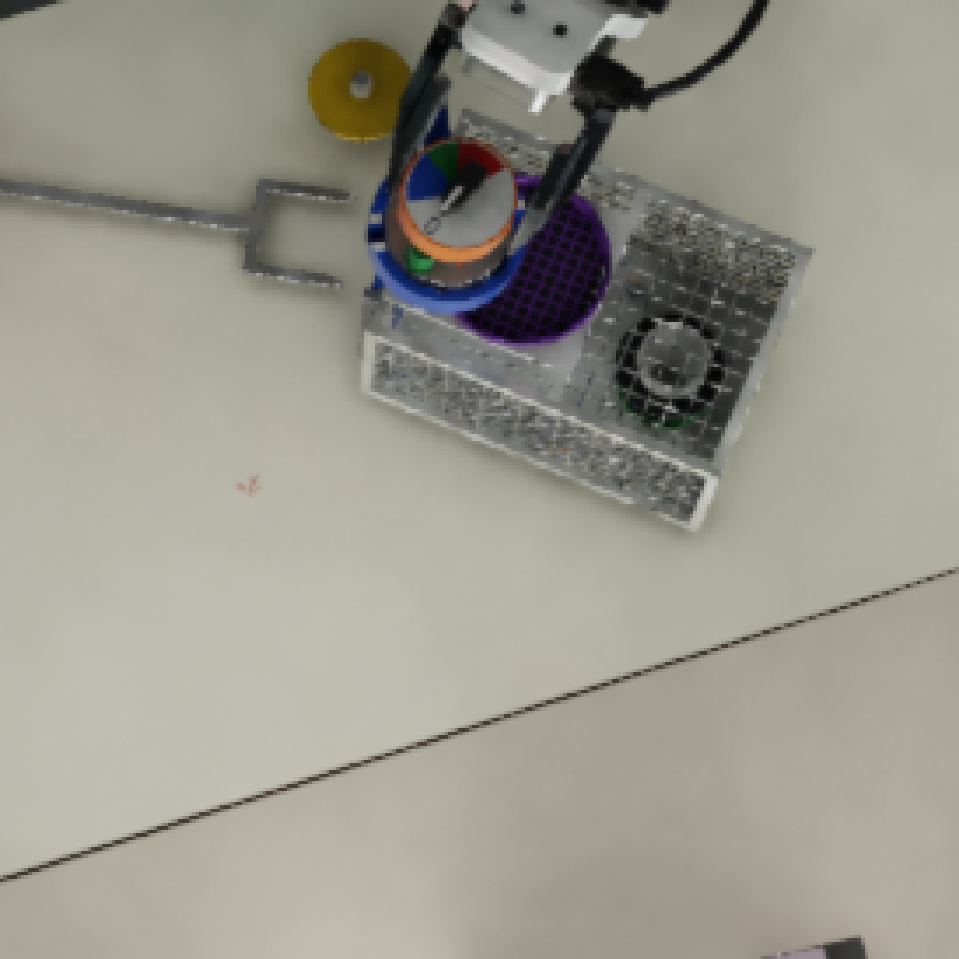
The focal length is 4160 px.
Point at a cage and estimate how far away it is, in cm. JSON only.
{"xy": [453, 372], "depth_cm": 194.5}
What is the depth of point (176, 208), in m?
1.968
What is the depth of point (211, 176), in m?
1.986
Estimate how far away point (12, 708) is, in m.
1.910
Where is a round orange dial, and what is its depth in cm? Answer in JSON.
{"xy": [477, 208], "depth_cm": 176.5}
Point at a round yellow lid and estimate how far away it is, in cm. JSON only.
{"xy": [351, 103], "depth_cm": 196.1}
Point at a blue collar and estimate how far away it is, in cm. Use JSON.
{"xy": [442, 302], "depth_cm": 180.9}
